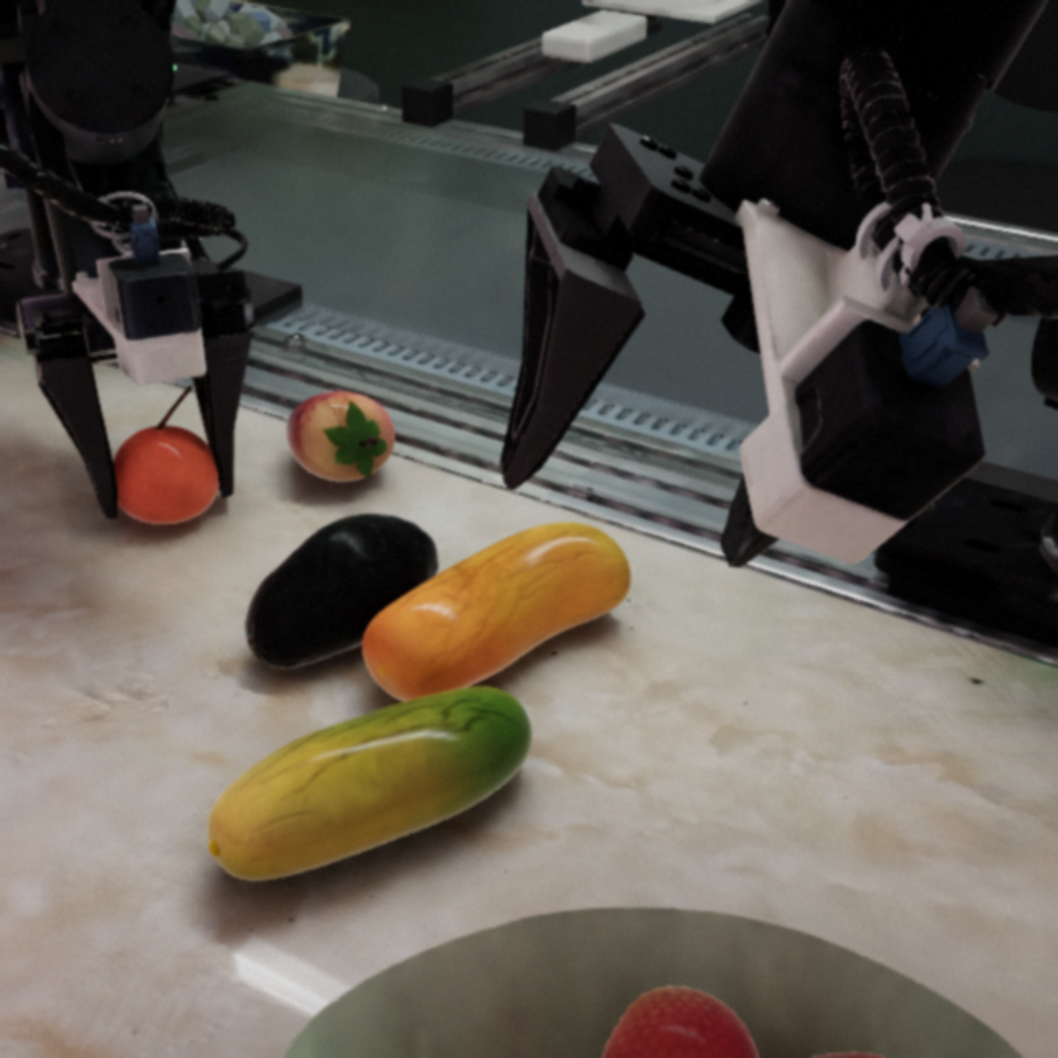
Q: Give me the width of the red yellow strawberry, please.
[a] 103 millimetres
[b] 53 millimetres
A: b
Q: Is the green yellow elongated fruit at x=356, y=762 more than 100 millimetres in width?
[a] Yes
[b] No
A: b
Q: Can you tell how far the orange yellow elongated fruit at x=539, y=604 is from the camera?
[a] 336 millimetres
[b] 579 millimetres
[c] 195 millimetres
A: b
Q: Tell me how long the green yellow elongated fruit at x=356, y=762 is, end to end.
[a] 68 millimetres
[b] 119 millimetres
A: b
